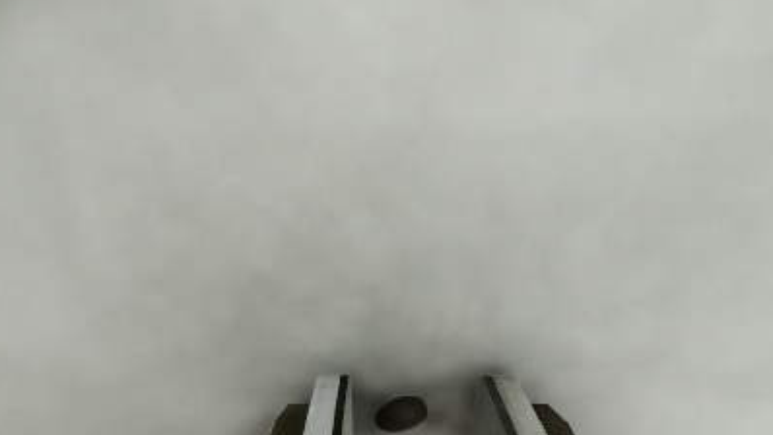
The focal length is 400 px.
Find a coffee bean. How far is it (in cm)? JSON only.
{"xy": [410, 410], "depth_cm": 8.2}
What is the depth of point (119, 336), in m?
0.081
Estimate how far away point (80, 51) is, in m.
0.061
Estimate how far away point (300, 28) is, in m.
0.060
